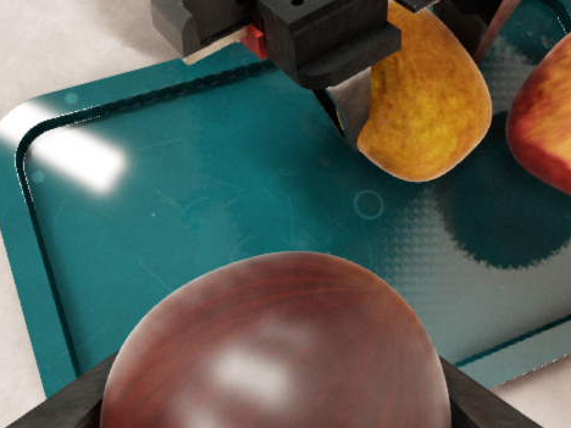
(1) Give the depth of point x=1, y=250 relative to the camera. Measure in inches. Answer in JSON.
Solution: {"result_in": 8.4}
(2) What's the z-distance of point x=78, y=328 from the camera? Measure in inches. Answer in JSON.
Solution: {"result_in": 8.2}
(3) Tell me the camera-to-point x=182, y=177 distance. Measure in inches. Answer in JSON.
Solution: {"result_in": 9.0}
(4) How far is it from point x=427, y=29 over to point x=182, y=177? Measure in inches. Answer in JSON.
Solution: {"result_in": 4.2}
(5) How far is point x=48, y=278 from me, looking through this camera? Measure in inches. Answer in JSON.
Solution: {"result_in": 8.1}
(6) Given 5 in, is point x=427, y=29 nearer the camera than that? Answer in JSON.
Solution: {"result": false}
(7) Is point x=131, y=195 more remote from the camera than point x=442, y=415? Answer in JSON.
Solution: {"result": true}
